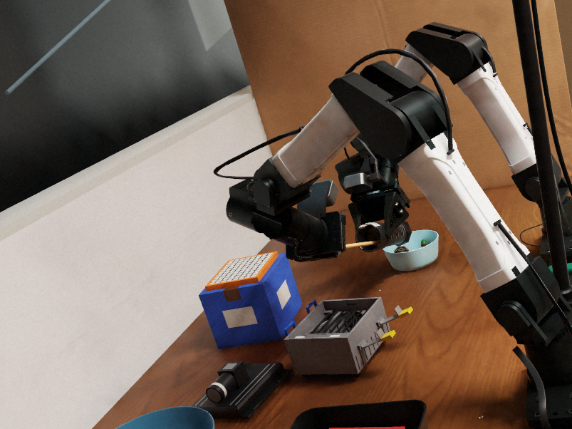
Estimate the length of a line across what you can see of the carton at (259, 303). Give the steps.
Actual span ≈ 19.3 cm
Edges: (208, 323), (297, 290)
Apparent span = √((297 − 208)² + (323 − 290)²) = 95 px
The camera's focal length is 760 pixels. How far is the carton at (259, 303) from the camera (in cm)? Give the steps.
Depth = focal length × actual span ÷ apparent span = 760 × 19.3 ÷ 95 = 154.4 cm
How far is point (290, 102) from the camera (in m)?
2.005
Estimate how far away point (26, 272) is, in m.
1.180
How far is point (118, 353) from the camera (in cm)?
136.1
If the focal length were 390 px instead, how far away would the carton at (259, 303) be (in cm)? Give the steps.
Depth = focal length × actual span ÷ apparent span = 390 × 19.3 ÷ 95 = 79.2 cm
